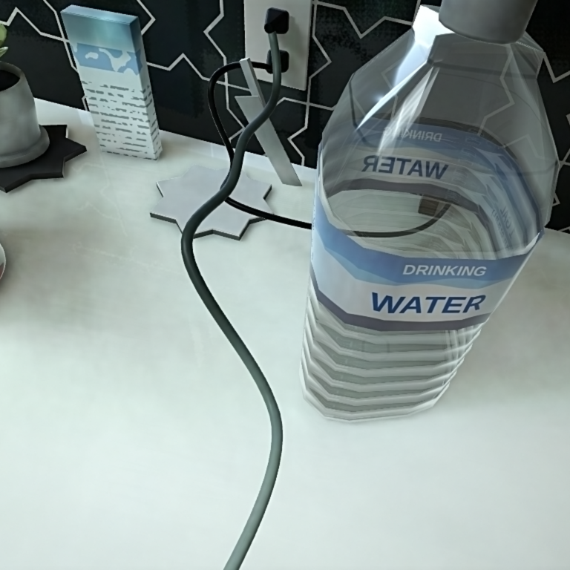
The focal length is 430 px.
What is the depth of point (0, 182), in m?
0.482
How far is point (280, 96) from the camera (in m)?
0.539
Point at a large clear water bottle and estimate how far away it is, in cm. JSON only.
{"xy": [424, 275], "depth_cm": 23.0}
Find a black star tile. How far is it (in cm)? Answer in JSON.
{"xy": [64, 154], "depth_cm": 53.2}
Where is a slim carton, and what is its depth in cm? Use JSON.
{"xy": [117, 131], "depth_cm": 53.5}
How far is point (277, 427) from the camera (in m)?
0.341
